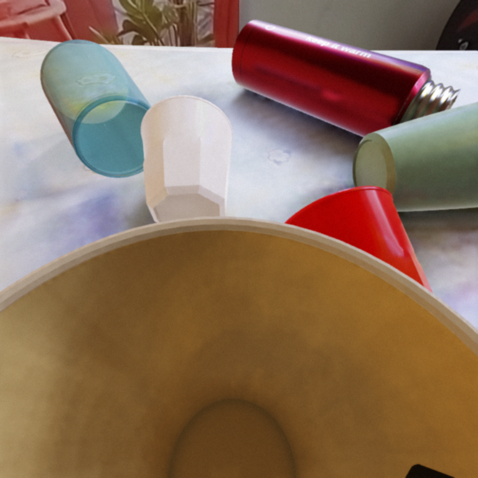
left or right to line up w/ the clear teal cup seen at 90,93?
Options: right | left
left
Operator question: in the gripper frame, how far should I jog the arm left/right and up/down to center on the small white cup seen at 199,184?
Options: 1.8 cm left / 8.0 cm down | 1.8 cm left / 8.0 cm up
1.8 cm left / 8.0 cm up
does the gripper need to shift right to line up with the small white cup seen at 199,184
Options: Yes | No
No
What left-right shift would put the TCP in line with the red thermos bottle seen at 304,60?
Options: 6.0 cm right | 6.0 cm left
6.0 cm right
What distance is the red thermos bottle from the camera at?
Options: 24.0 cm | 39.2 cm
24.0 cm
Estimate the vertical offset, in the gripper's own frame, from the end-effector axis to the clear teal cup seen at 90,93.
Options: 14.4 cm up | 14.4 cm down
14.4 cm up
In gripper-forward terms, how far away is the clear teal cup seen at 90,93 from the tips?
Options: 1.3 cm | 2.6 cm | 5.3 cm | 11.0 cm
11.0 cm
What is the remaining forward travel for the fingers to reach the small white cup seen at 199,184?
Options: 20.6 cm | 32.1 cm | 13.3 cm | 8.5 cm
8.5 cm
